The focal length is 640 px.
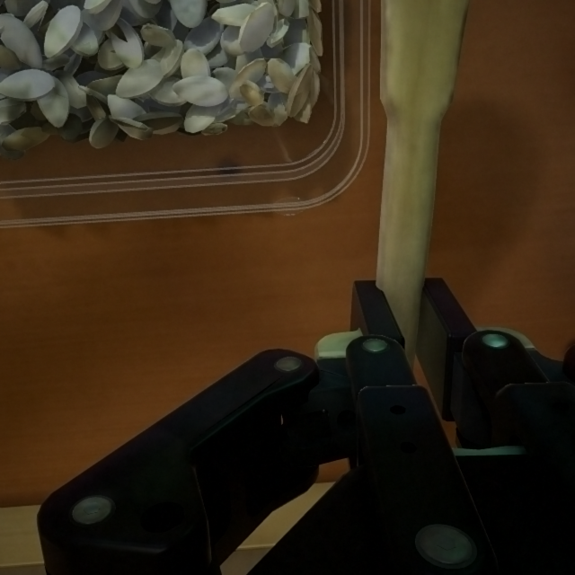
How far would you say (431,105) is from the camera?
0.135 meters

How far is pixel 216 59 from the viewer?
225 mm

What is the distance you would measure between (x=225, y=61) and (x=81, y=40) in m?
0.048

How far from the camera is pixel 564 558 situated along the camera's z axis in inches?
3.13

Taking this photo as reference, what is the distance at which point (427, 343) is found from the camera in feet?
0.522

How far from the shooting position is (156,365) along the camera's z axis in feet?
1.130

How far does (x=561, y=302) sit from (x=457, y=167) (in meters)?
0.096

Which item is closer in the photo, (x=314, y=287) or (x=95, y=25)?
(x=95, y=25)

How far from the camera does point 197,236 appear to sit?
0.305 metres

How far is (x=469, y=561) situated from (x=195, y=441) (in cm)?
4.6

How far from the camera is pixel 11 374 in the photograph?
346 mm

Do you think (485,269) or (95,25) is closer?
(95,25)

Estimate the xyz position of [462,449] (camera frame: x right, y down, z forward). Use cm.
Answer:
(2.8, 2.6, 10.2)

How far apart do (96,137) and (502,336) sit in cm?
15.4

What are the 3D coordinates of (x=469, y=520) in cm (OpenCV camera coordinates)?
(2.2, 2.8, 7.7)

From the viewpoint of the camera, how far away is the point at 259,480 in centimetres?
12.7

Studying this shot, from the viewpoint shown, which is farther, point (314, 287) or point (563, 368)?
point (314, 287)
